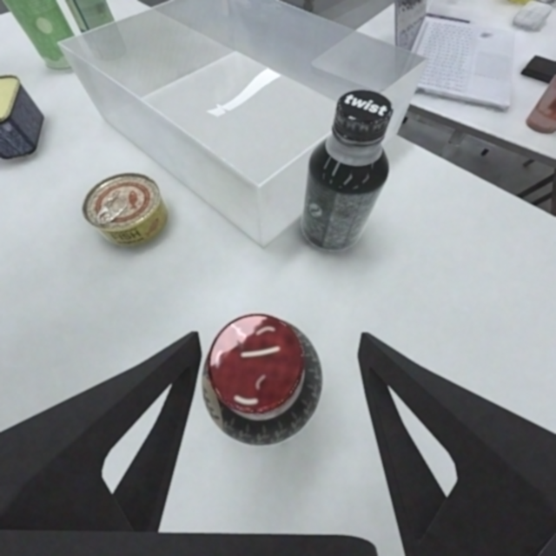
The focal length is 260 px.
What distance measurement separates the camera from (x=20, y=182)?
1.064 feet

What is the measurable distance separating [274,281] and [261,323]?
157mm

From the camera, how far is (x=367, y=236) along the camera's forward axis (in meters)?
0.287

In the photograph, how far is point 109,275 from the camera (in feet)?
0.870

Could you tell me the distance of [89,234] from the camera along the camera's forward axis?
0.289 metres

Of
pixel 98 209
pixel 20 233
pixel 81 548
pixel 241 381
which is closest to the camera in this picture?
pixel 81 548

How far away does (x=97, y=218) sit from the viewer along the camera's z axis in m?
0.259

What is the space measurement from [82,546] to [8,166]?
18.66 inches

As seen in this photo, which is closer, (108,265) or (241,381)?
(241,381)

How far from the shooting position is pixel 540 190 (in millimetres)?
1377

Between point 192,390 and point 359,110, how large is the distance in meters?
0.186

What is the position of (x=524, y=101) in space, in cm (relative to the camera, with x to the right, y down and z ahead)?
(54.0, -38.8, 58.0)

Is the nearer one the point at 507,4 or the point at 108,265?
the point at 108,265

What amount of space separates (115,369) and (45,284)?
0.121 m

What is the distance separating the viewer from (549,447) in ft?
0.153

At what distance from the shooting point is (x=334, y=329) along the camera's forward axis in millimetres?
240

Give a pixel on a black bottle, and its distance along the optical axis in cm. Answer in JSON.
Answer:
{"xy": [335, 167], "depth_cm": 19.4}

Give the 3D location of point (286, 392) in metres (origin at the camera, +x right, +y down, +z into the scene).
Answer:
(0.003, 0.041, 0.094)
